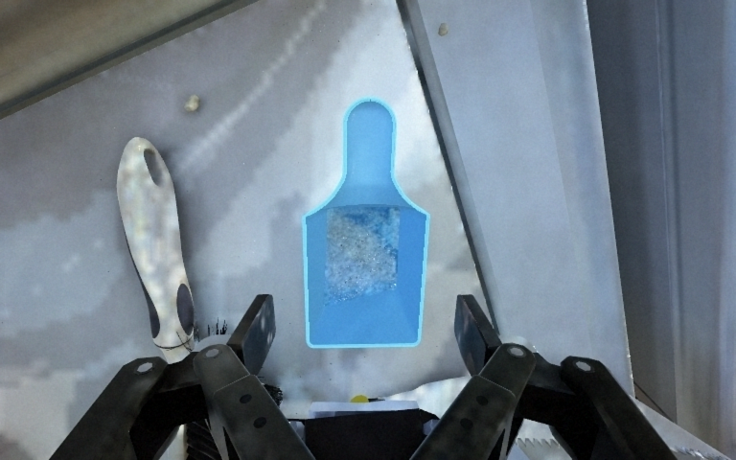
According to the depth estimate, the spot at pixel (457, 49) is 173 millimeters from the camera.
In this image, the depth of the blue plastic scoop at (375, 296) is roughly 210 millimeters.
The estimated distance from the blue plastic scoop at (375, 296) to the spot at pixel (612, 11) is 263 millimeters.
